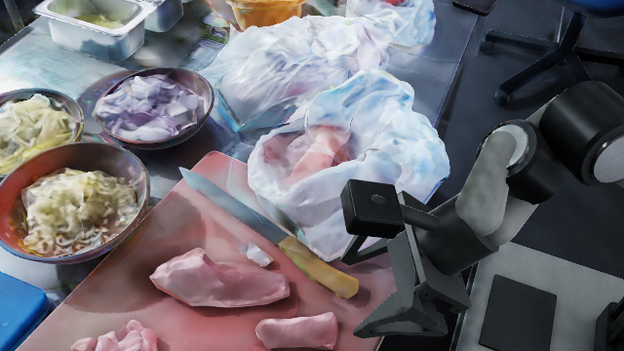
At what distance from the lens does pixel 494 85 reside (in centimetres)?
220.2

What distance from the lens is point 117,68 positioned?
0.930 metres

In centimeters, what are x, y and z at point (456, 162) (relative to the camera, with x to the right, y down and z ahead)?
(48.9, -4.4, 191.4)

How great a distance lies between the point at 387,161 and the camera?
0.655m

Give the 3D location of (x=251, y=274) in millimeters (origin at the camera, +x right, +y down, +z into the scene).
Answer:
(-68, 111, 634)

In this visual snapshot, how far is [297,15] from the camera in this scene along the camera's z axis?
0.994 meters

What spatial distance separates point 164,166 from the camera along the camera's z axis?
2.581ft

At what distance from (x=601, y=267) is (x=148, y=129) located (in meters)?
1.412

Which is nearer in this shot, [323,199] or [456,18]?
[323,199]

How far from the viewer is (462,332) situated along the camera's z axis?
1.313 metres

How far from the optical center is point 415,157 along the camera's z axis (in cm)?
66.9

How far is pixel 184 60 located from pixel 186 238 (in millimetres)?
387

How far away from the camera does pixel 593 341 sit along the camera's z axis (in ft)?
4.200

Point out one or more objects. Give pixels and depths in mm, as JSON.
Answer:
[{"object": "raw pork strip", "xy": [315, 336], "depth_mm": 590}, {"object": "swivel chair", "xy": [563, 54], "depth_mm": 2167}, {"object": "chopped red onion", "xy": [155, 97], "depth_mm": 821}]

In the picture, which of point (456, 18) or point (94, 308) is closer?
point (94, 308)

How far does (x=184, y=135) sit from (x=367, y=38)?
0.278m

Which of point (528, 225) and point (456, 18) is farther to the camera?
point (528, 225)

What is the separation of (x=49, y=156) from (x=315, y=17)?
0.436m
